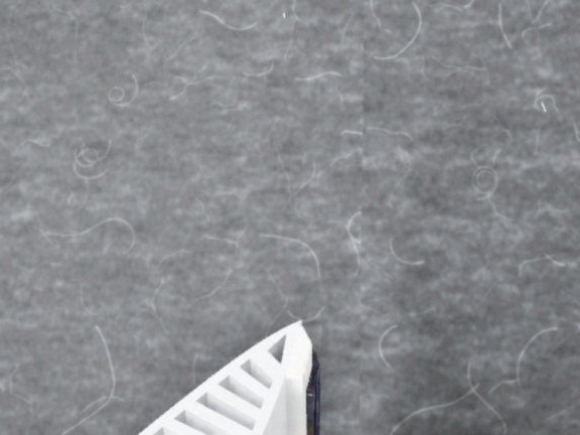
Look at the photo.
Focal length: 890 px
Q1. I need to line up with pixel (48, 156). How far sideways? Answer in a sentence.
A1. Compared with the fingertips, pixel (48, 156) sits off to the side by 6.5 cm to the left.

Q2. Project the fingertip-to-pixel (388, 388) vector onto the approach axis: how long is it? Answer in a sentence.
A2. Along the tool axis, pixel (388, 388) sits beyond the tool tip by 1.3 cm.

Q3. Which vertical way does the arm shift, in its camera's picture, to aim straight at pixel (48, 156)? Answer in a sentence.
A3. For the jaws to point directly at pixel (48, 156), the camera frame direction is up.

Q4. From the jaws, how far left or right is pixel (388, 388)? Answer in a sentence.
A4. I need to move sideways to line up with pixel (388, 388), and the move is 0.7 cm to the left.

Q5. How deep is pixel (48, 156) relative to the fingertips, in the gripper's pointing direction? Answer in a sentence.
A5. For the fingertips to be even with pixel (48, 156), the arm must advance 3.3 cm.

